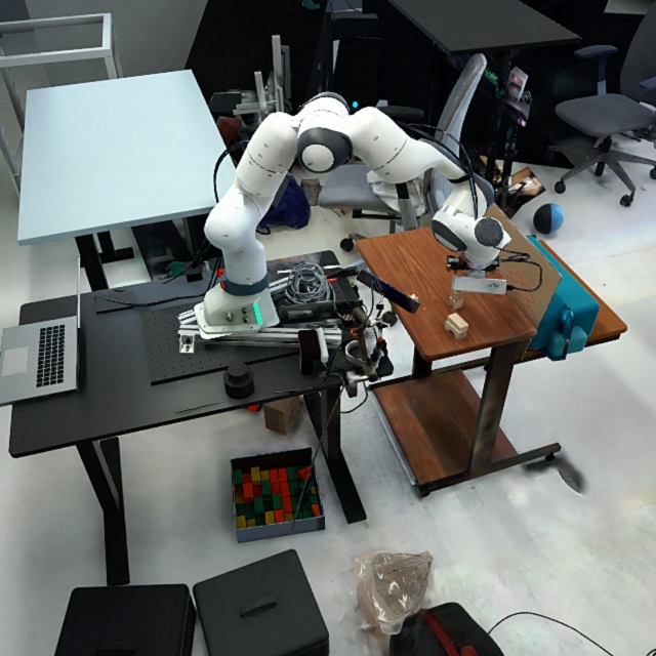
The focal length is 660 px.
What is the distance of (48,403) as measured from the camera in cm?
172.6

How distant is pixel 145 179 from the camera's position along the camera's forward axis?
240.0cm

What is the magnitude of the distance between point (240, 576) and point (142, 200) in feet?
4.207

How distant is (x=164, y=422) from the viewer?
5.515 feet

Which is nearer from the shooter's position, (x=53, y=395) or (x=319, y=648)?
(x=53, y=395)

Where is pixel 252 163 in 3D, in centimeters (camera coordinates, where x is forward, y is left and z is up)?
(151.9, 17.3, 37.8)

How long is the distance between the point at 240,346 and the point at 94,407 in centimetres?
41.6

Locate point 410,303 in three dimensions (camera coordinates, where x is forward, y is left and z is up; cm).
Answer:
(157.1, -19.6, 5.7)

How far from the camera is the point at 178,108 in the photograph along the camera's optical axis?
287.2cm

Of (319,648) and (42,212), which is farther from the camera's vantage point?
(42,212)

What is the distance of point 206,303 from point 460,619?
1.139m

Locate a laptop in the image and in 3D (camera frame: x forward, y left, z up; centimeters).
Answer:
(49, 372), at (178.9, 75.2, -12.0)

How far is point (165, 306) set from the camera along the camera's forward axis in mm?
2017

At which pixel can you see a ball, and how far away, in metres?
[549, 216], 3.486 metres

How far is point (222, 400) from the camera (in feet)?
5.676

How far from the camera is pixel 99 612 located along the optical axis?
1861mm

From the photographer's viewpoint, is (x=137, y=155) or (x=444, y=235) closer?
(x=444, y=235)

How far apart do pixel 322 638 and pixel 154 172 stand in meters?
1.675

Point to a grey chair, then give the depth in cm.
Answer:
(355, 193), 282.2 cm

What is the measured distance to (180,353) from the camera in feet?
6.047
